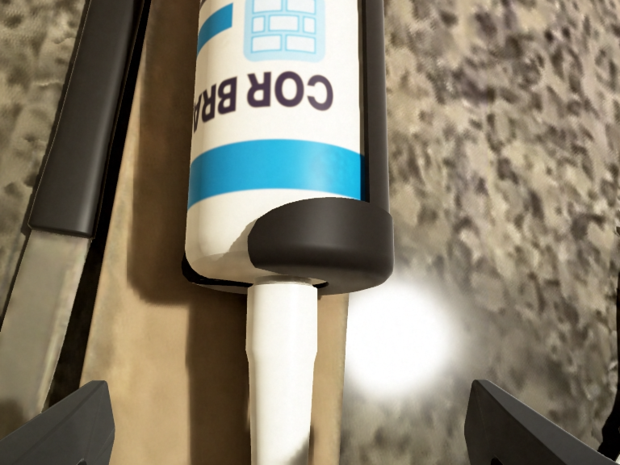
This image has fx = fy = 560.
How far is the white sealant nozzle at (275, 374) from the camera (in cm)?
13.1
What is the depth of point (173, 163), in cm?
16.4
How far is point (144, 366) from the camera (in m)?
0.149
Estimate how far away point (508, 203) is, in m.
0.216
